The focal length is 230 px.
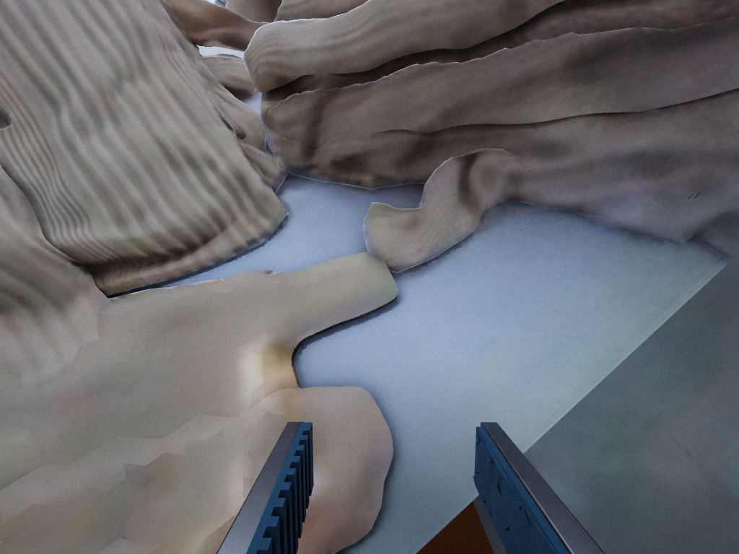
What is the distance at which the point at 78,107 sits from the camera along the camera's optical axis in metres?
0.180

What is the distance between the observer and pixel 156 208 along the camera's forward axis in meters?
0.177

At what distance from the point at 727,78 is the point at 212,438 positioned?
0.351 meters

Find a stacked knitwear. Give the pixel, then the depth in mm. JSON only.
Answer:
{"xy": [305, 81], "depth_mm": 211}

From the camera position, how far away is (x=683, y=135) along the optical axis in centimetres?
14.9

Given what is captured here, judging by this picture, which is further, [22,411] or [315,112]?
[315,112]

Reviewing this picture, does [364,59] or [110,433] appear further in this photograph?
[364,59]

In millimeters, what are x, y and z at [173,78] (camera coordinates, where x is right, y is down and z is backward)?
(-183, -186, -214)

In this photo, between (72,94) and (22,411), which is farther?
(72,94)

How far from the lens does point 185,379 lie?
0.143 metres

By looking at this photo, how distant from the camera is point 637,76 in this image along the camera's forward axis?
5.42 inches

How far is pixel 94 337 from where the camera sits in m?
0.154

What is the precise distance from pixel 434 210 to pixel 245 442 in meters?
0.197

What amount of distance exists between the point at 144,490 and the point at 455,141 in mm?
313

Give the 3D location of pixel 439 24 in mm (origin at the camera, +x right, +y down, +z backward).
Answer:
(46, -166, -150)

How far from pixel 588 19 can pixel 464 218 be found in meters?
0.136

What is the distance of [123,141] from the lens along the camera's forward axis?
179 millimetres

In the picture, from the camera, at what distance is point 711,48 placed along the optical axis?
4.96 inches
